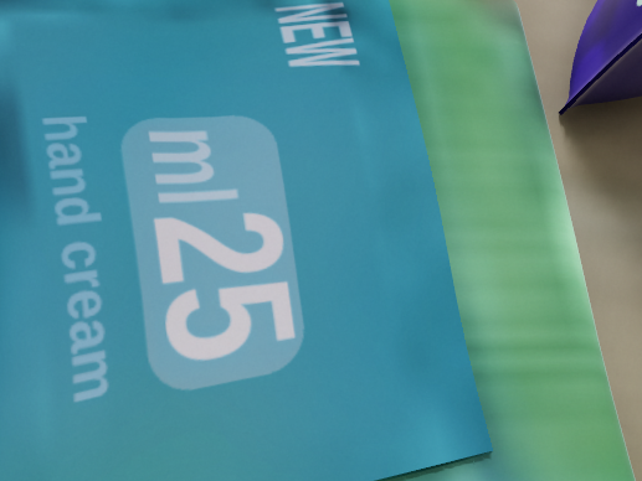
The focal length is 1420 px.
Estimate the camera's range to the spot at (324, 291).
Answer:
25.3 centimetres
What distance separates the spot at (334, 270) from the spot at (313, 120)?
Answer:
3.4 centimetres
I'd like the distance from the camera to the spot at (196, 234).
Answer:
25.0 centimetres
Distance, the spot at (363, 96) to the spot at (551, 397)?
Answer:
7.1 centimetres
The spot at (313, 120) is how far from the camera?
Answer:
27.4 centimetres
Report the depth value at the spot at (496, 434).
Answer:
25.1 centimetres
From where this photo was taken, how far away is the spot at (363, 96)?
Answer:
28.3 centimetres
Find the depth of the spot at (334, 270).
Answer:
25.6 centimetres
